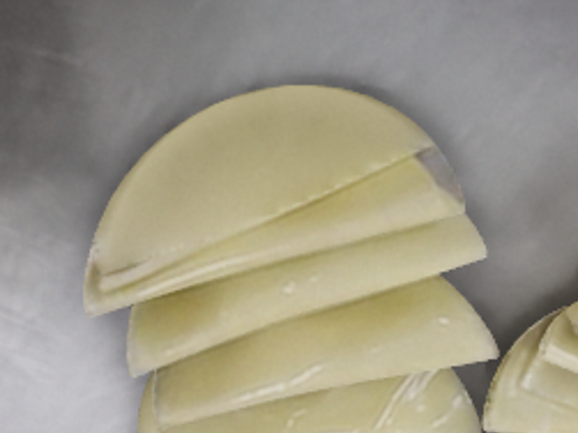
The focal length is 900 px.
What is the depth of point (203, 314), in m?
0.23
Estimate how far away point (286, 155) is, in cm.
22.2
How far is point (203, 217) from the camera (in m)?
0.22
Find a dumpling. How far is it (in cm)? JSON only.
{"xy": [325, 178], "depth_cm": 22.1}
